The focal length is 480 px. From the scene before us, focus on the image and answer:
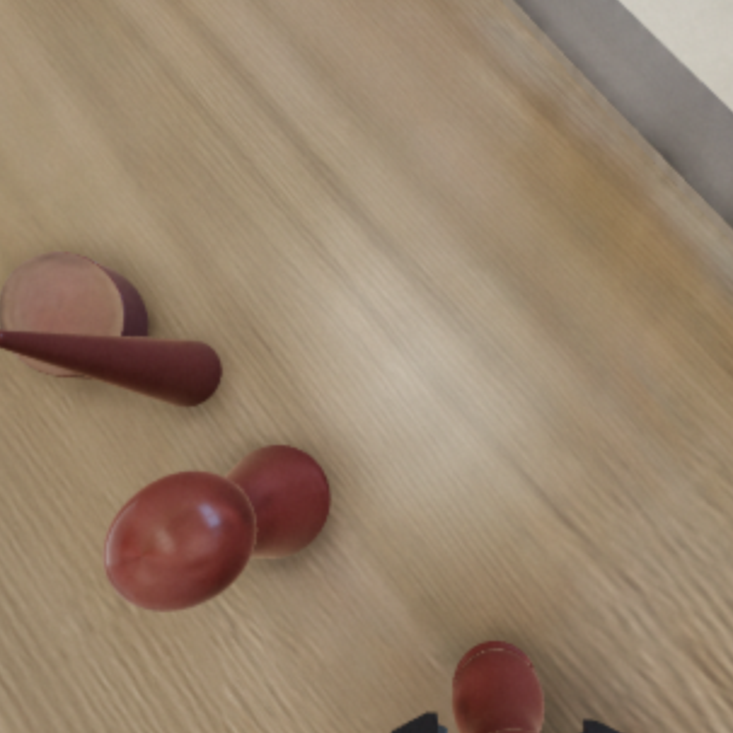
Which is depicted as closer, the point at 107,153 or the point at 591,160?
the point at 591,160

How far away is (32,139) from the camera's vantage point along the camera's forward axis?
8.60 inches

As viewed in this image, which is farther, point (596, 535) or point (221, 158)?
point (221, 158)

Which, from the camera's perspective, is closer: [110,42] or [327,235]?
[327,235]

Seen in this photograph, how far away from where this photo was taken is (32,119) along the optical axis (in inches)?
8.65

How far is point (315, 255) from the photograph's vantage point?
0.619 ft

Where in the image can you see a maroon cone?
[102, 359]

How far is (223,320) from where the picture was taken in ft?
0.633

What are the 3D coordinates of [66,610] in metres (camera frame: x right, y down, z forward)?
(-0.097, 0.083, 0.192)

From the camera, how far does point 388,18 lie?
0.639ft

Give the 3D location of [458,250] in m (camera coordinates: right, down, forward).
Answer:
(0.038, -0.045, 0.177)

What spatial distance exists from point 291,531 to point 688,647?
138 millimetres

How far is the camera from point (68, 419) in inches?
7.88

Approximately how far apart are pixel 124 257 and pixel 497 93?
0.159m

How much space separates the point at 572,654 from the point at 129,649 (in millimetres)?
150

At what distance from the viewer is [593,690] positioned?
0.151 meters

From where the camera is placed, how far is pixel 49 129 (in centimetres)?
21.8

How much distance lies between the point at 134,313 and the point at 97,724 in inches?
5.44
